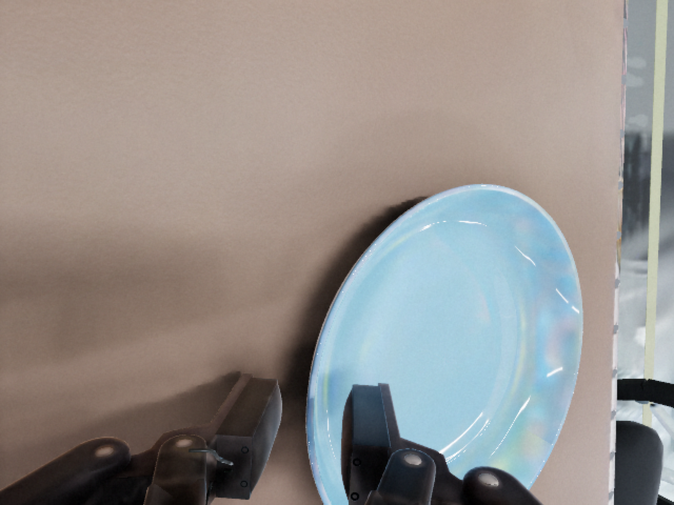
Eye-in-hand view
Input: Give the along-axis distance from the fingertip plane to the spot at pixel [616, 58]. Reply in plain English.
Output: Measured along the approach axis, the fingertips are short of the spot at pixel [616, 58] by 16.1 cm.
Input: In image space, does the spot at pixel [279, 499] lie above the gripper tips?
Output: No.
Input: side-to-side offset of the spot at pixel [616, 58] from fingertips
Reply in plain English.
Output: Centering the tool tip on the spot at pixel [616, 58] calls for a sideways translation of 20.9 cm to the right.
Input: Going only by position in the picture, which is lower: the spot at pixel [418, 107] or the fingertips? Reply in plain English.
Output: The fingertips are lower in the picture.
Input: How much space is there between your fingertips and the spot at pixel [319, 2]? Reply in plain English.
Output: Distance from the fingertips to the spot at pixel [319, 2]: 17.0 cm.
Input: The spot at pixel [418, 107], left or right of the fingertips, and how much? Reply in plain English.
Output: The lateral shift required before the jaws line up with the spot at pixel [418, 107] is 4.9 cm to the right.
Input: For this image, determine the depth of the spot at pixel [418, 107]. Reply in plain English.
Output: In camera coordinates, the spot at pixel [418, 107] has a depth of 21.4 cm.
